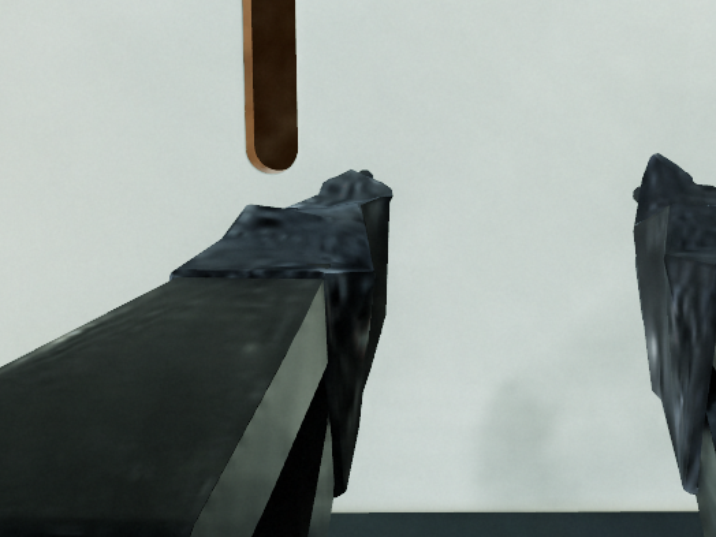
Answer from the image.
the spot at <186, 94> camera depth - 0.203 m
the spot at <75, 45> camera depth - 0.203 m
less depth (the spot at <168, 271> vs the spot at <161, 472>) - the spot at <161, 472>
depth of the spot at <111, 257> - 0.206 m
